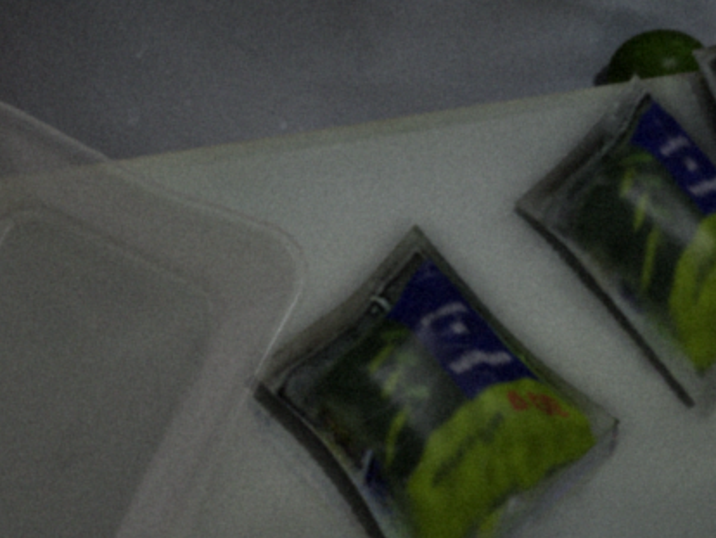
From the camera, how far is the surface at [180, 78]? Relative to the camera, the surface at [180, 78] sits at a depth of 0.673 metres.
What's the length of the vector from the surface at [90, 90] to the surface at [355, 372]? Straight-line distance, the surface at [90, 90] to the surface at [355, 372]: 0.241 metres.
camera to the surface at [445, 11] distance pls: Measured from the camera, the surface at [445, 11] is 0.715 metres away.
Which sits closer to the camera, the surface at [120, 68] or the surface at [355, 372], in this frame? Of the surface at [120, 68] and the surface at [355, 372], the one in front from the camera's view is the surface at [355, 372].
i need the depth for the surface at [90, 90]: The camera depth at the surface at [90, 90] is 0.662 metres.
